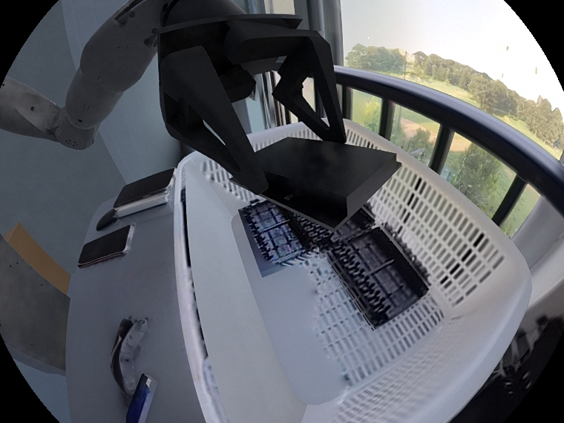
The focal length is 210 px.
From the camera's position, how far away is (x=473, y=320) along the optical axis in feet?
0.410

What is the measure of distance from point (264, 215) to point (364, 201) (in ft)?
0.826

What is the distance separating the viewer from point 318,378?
17.2 centimetres

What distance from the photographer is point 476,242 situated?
0.517 ft

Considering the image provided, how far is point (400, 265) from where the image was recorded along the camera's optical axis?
0.788ft

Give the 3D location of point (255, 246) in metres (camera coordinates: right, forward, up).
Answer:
(-0.037, 0.290, -0.049)

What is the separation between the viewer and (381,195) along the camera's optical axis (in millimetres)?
286

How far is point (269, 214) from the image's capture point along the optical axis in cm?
33.2

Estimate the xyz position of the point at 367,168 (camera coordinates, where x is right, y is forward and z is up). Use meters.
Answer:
(0.040, 0.093, 0.020)

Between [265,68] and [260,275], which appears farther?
[260,275]

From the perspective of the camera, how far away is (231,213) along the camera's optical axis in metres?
0.354

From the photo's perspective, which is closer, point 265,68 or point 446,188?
point 265,68

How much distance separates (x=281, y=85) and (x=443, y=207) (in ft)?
0.708

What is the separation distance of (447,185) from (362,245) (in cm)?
13.7

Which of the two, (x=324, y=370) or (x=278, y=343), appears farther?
(x=278, y=343)

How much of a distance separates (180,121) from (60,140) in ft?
1.612

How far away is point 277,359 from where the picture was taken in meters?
0.190
